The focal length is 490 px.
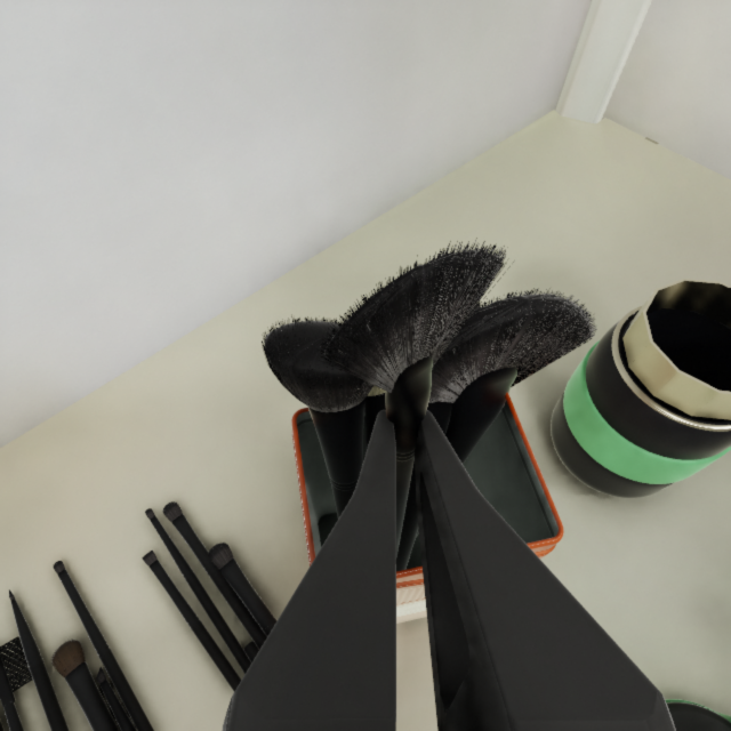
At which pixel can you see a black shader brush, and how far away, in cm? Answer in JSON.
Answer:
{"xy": [219, 552], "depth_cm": 28.0}

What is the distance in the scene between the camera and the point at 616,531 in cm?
29.5

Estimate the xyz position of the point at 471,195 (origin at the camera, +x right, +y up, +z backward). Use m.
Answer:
(0.099, 0.159, -0.461)

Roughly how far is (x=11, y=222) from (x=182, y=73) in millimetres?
112

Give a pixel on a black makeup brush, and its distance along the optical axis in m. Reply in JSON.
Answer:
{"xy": [67, 663], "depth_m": 0.250}

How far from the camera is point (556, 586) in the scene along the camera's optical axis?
7.2 cm

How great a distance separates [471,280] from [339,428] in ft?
0.295

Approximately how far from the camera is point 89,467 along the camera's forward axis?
1.032 feet

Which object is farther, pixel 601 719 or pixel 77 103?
pixel 77 103

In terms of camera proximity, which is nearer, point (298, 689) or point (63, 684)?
point (298, 689)

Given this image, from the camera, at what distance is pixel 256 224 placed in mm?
351

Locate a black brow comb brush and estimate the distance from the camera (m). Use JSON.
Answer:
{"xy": [9, 695], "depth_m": 0.245}

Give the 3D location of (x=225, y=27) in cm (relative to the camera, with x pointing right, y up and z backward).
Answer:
(-7.1, 17.2, -25.1)

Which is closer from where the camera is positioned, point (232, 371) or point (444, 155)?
point (232, 371)

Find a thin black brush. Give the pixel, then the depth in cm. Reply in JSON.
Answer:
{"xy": [111, 668], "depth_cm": 25.0}

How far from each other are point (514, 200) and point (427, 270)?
1.380ft

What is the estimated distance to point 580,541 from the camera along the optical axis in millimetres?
291

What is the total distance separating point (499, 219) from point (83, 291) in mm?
336

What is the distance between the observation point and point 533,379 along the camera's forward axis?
0.352 m

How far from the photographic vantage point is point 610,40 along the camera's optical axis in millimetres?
466

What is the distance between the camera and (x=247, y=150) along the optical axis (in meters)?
0.306
